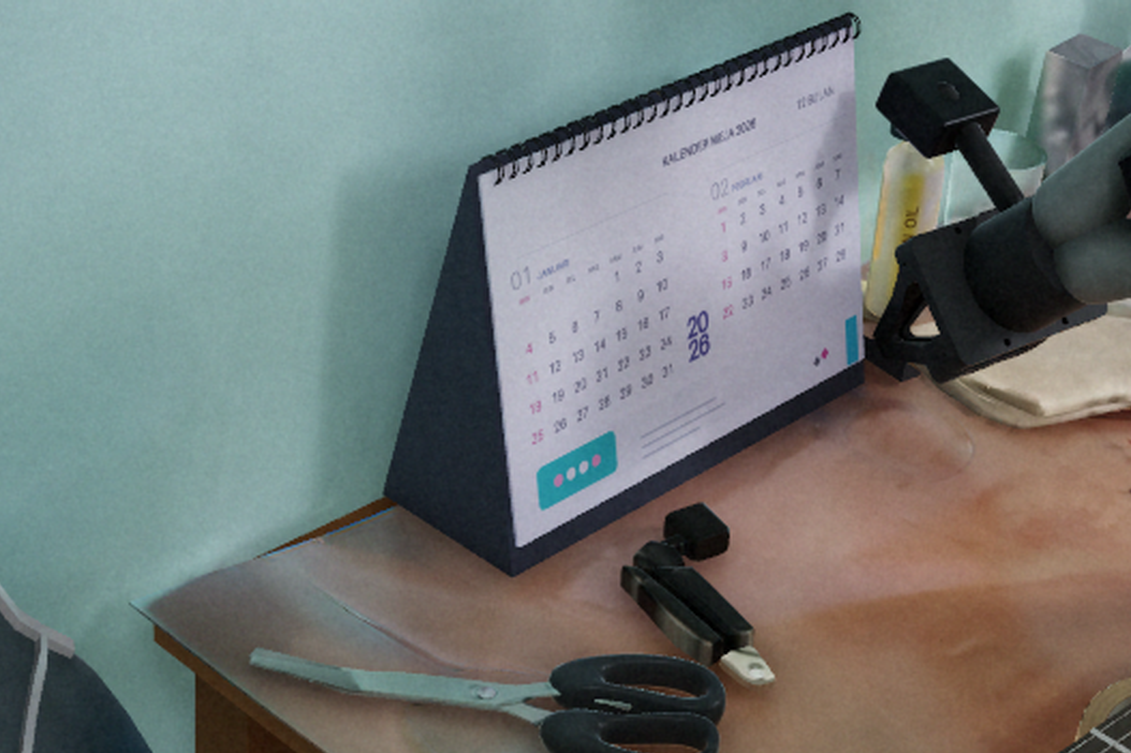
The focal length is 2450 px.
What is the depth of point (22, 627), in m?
0.771
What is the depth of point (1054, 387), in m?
1.220
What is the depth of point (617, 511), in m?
1.109
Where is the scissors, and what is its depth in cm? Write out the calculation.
Location: (640, 713)
Opposite edges: (249, 663), (718, 730)
Apparent size = sqrt((718 - 249)**2 + (730 - 663)**2) = 474 px
Real size ~ 19.1 cm
Distance from the camera = focal length * real size / apparent size = 2450 * 19.1 / 474 = 98.7 cm
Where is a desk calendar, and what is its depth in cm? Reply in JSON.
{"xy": [548, 344], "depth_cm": 104.5}
